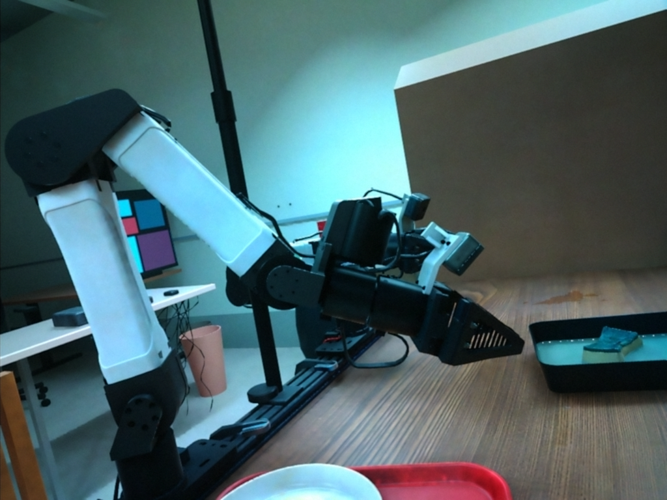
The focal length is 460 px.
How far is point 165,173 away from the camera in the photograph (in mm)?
452

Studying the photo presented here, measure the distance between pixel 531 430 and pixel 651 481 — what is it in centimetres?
13.1

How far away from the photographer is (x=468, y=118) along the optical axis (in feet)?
4.19

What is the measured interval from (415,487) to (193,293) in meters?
1.97

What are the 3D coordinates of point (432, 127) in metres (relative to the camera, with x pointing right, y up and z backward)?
(0.284, 0.351, -1.327)

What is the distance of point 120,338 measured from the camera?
0.46 metres

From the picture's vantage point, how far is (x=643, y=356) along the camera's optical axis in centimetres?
65.9

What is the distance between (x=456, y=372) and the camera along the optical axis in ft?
2.44

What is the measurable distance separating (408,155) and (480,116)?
0.746ft

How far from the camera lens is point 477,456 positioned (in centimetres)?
51.7

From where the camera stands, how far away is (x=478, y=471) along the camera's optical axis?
46.8 centimetres

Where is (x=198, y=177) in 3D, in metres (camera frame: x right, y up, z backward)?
(-0.133, 0.072, -0.457)

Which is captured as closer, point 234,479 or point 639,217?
point 234,479

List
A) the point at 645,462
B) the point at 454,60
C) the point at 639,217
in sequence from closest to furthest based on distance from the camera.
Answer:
the point at 645,462
the point at 639,217
the point at 454,60

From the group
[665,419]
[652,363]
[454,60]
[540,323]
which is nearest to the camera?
[665,419]

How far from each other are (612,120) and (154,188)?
111.2cm

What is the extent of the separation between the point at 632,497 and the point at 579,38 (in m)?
1.07

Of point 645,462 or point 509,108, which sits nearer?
point 645,462

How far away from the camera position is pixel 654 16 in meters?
1.05

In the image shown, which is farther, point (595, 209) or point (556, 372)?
point (595, 209)

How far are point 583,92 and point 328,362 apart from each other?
0.92 metres

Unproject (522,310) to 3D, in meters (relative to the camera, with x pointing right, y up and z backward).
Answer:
(0.403, -0.130, -0.992)

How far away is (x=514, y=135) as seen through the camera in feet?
4.04
